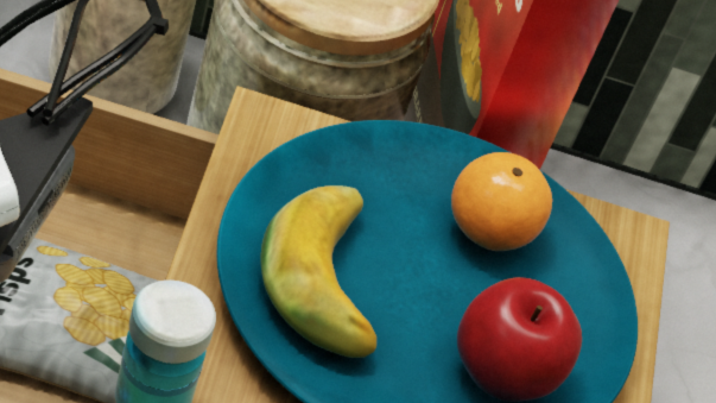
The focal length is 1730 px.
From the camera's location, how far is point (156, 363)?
90.3cm

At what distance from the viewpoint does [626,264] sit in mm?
1116

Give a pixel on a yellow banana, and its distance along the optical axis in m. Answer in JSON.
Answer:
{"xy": [335, 329], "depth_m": 0.982}

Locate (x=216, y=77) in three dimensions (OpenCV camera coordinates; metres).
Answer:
(-0.100, -0.087, 1.218)

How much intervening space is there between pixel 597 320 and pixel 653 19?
0.313 meters

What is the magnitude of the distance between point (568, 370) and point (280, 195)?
8.41 inches

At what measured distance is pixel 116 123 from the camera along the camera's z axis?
114.2 cm

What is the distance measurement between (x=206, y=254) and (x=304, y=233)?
67mm

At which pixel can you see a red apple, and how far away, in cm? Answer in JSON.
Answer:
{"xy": [524, 333], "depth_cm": 96.8}

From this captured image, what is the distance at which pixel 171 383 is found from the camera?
91.1cm

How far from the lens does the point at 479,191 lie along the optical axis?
1.055 meters

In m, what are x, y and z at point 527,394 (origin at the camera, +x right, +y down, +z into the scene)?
(0.096, 0.109, 0.985)

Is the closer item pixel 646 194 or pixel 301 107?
pixel 301 107

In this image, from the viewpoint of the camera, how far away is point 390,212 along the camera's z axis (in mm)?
1092

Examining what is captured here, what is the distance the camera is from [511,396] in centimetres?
98.8

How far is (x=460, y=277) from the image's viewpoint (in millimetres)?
1069

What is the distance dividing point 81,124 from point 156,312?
114 millimetres
